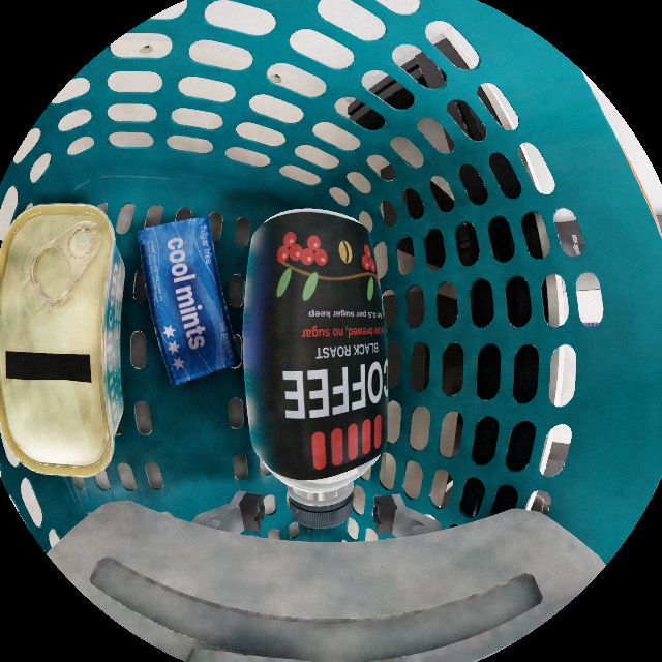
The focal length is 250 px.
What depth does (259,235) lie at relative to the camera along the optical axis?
4.19 inches

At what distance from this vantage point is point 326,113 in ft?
0.272

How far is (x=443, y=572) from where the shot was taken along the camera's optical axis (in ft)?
0.157

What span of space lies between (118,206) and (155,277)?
0.057 meters

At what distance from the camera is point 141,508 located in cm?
6.9

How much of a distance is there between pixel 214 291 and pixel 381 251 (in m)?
0.156

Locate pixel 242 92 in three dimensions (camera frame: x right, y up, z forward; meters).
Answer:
(-0.037, 0.100, 0.066)

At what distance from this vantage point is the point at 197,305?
4.25 inches

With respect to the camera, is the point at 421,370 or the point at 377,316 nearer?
the point at 377,316

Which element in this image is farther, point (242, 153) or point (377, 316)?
point (242, 153)

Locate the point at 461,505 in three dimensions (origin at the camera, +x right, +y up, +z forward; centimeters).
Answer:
(7.5, -10.0, 10.5)

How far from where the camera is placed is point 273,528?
0.143m

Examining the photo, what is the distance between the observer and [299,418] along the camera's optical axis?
0.090 m

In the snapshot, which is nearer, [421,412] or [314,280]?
[314,280]

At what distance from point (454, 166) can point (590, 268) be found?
81 mm

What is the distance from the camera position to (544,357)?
78 millimetres

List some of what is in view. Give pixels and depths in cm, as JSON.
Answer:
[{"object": "teal basket", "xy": [220, 183], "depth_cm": 12.4}, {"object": "coffee bottle", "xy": [333, 310], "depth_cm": 9.5}, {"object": "blue packet", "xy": [185, 247], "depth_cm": 10.3}]

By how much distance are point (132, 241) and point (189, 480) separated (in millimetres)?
141
